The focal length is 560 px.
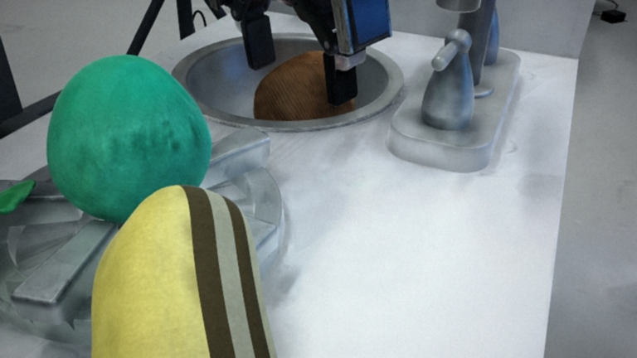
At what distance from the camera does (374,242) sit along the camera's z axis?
0.253 meters

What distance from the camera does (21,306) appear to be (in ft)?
0.616

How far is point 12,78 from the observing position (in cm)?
115.3

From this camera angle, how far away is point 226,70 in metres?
0.446

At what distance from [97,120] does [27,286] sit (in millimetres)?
62

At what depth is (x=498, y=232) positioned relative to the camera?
0.260 meters

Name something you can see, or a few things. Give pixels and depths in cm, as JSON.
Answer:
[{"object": "green round toy", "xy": [117, 111], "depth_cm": 20.4}, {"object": "tap knob", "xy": [451, 93], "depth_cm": 29.8}]

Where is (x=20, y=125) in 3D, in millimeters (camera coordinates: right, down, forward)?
(-614, -110, 1151)

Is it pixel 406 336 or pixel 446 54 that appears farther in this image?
pixel 446 54

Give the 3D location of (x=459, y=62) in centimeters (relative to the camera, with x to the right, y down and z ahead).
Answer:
(7.4, -6.1, 29.3)

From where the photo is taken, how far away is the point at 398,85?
38.4cm

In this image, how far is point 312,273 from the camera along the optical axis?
23.6cm

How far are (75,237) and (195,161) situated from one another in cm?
5.4

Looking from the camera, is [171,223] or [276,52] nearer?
[171,223]

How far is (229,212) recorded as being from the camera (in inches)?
6.98

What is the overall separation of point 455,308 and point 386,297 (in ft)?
0.089

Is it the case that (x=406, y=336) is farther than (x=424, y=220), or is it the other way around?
(x=424, y=220)

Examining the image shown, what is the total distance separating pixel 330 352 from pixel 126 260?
0.084m
